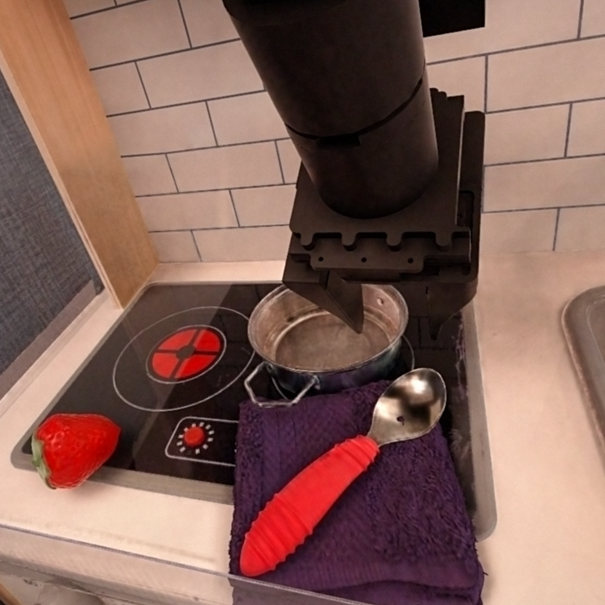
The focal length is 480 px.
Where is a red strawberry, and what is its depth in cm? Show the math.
Location: (76, 447)
Opposite edges: (48, 419), (95, 470)
Size in the image = sqrt((95 - 48)^2 + (470 - 419)^2) = 69 px
Physical size ≈ 3.8 cm
Distance = focal length * physical size / size in the image = 480 * 3.8 / 69 = 26.4 cm
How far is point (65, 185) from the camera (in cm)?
36.0
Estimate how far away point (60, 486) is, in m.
0.26
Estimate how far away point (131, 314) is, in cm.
41.0
